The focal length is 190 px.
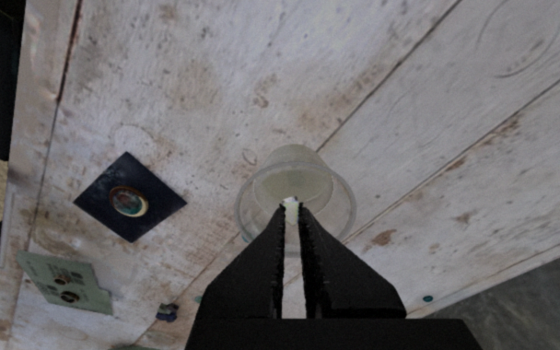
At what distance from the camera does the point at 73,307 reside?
350 millimetres

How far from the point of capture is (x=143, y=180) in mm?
211

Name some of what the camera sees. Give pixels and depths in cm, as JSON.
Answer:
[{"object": "flat green sandpaper sheet", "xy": [33, 267], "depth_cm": 29.8}, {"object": "white stone", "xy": [289, 215], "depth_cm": 12.8}, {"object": "dark multicolour oval stone", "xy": [131, 200], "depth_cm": 21.3}]

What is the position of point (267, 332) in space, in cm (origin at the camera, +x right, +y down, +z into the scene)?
(-0.3, 3.8, 4.8)

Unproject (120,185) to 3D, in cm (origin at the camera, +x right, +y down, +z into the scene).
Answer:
(-17.4, 0.9, 21.6)

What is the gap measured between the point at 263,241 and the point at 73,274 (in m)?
0.393

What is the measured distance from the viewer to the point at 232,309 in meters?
0.052

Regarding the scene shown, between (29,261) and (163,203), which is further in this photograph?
(29,261)

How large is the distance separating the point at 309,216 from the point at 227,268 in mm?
54

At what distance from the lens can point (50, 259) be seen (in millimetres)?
287

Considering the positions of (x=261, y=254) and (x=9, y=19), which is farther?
(x=9, y=19)

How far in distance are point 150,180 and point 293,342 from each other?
0.219 metres

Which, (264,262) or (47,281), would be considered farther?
(47,281)

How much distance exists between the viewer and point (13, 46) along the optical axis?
314 mm

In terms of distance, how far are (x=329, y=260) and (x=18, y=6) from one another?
26.18 inches

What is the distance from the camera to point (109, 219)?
0.791ft

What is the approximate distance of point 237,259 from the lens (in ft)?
0.232

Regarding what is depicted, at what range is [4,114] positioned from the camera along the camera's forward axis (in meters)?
0.371
